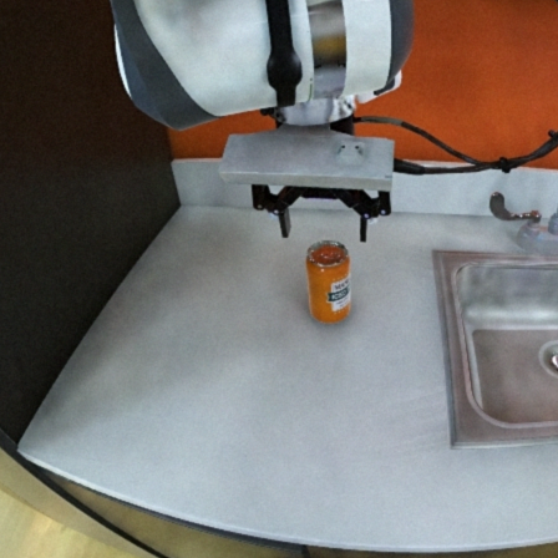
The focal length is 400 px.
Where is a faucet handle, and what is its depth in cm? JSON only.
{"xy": [501, 213], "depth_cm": 63.8}
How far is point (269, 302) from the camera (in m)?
0.59
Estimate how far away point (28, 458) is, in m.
0.37
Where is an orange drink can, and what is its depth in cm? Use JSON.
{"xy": [330, 253], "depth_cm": 51.1}
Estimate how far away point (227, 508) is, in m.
0.33
